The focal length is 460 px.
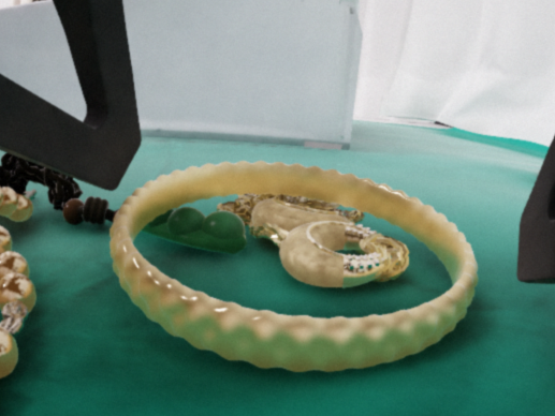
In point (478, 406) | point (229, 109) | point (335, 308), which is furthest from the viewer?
point (229, 109)

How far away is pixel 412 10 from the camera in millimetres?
687

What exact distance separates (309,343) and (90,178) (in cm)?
5.7

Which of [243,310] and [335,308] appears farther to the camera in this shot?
[335,308]

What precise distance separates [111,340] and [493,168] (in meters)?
0.249

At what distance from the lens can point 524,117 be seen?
0.466 meters

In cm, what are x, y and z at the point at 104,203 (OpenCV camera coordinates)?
(-4.5, -0.2, 11.3)

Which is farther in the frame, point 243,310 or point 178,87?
point 178,87

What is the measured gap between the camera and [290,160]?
0.236 m

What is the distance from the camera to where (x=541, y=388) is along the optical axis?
5.1 centimetres

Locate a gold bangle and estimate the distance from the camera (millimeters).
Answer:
(221,325), 55 millimeters

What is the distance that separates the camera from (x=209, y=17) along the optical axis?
275mm

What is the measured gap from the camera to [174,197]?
100 mm

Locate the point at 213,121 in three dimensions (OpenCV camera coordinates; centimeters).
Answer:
(-4.2, -5.6, 29.2)

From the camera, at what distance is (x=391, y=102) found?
2.363ft

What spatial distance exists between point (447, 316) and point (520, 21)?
0.530 metres

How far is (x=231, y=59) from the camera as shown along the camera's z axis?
28.0cm

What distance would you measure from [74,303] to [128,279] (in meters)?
0.016
